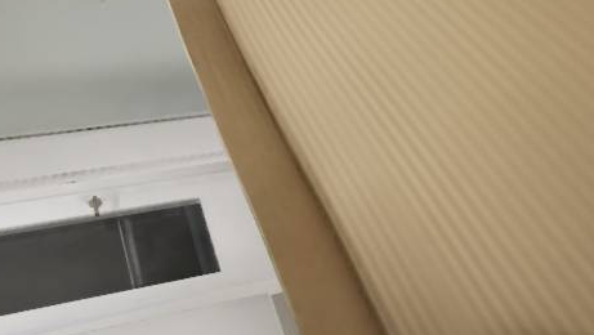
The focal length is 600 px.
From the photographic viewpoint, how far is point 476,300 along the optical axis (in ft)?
0.439

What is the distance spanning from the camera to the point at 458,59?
0.158m

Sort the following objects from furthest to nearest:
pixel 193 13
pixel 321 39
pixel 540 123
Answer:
pixel 193 13, pixel 321 39, pixel 540 123

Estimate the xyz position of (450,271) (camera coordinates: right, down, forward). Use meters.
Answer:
(0.035, 0.024, 0.140)

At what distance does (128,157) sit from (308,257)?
5.564 feet

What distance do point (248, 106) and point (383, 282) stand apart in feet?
0.268

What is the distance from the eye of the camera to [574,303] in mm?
120

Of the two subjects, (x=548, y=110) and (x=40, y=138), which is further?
(x=40, y=138)

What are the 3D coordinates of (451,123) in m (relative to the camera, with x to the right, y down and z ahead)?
(0.039, -0.011, 0.153)

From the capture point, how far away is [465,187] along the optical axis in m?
0.144

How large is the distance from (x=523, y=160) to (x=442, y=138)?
22 mm

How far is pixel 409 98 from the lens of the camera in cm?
16.5

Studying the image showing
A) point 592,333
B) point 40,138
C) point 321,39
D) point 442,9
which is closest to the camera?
point 592,333

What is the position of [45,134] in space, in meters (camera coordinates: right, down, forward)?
(-0.679, -0.089, 1.607)

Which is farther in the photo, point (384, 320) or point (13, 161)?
point (13, 161)

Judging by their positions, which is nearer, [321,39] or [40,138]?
[321,39]

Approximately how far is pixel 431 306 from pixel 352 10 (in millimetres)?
98

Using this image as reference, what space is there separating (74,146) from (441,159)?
1640mm

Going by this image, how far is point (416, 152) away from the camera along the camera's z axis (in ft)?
0.516

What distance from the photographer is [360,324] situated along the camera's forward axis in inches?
5.73

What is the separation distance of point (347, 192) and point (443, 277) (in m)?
0.039

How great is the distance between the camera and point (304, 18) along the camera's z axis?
0.687 ft

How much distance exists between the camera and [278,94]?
0.205m
